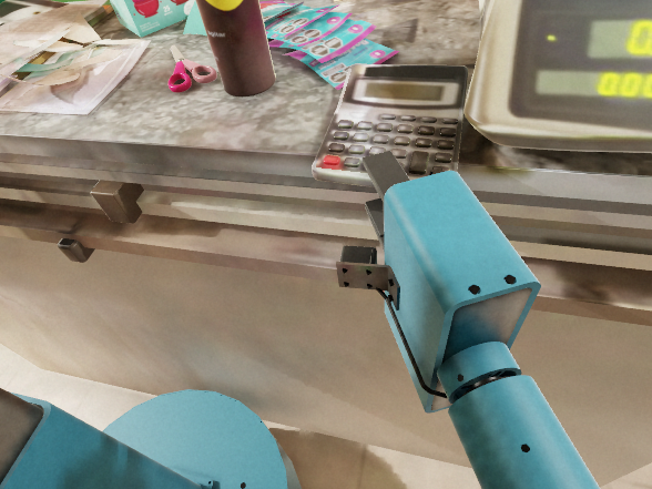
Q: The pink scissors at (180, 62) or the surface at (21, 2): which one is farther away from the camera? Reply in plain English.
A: Of the pink scissors at (180, 62) and the surface at (21, 2), the one farther from the camera is the surface at (21, 2).
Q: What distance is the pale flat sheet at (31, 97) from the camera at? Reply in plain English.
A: The depth at the pale flat sheet at (31, 97) is 51.3 cm.
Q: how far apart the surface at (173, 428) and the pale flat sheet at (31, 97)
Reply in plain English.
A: The distance separating the surface at (173, 428) and the pale flat sheet at (31, 97) is roughly 82.9 cm.
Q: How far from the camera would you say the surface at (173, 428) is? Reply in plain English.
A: Seen from the camera, the surface at (173, 428) lies at a depth of 103.8 cm.
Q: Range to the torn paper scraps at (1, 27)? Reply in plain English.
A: In camera coordinates, the torn paper scraps at (1, 27) have a depth of 62.0 cm.
